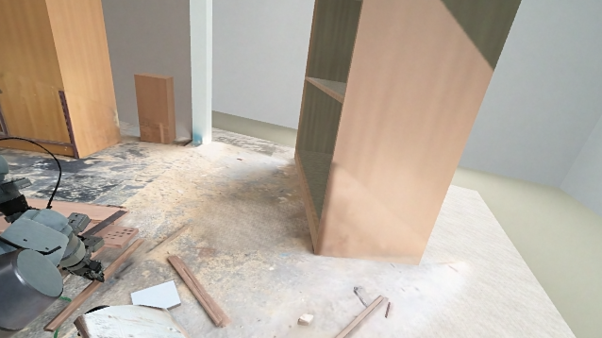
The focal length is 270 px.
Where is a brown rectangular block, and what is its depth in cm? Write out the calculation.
Location: (157, 120)
Edges: (153, 73), (157, 142)
Size in pixels = √((157 − 153)² + (142 − 73)²) = 69 px
Real size ≈ 56.0 cm
Distance = focal length × real size / size in pixels = 270 × 56.0 / 69 = 219.1 cm
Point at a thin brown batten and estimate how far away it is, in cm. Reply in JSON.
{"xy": [209, 308], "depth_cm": 92.3}
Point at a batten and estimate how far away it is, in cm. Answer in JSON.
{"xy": [371, 308], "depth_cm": 103.1}
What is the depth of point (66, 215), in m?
1.14
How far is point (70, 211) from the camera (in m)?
1.17
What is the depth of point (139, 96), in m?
2.19
